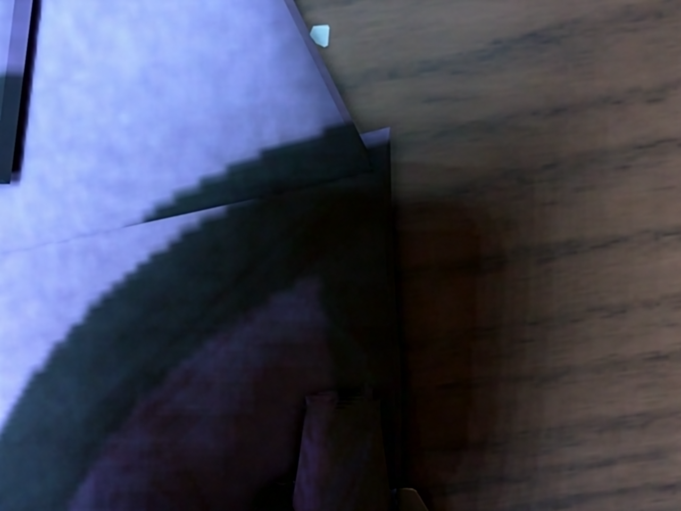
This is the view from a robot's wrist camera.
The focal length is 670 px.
### Can you tell how far pixel (78, 174) is from the camera? [centimeters] Leave out the unit.
8.9

### How distant is pixel (373, 463) from pixel (635, 108)? [centimeters] Leave out the unit.
6.1

### How far does pixel (175, 150) lie from the point of view of this shot? [centimeters] Leave out the unit.
8.9

### How far off is pixel (373, 463) from whoever took this picture? [centimeters] Leave out the unit.
8.2

### Give an estimate of the distance between pixel (78, 174) and pixel (442, 163). [centimeters] Leave out the unit.
5.0

### I'd like to know the distance between pixel (282, 456) and pixel (335, 114). [centimeters] Leave out the unit.
4.7

### How far is pixel (442, 163) from where the picture was taken? [centimeters] Leave out the unit.
9.4

### More than 4 centimetres between the camera and pixel (282, 456)?
yes

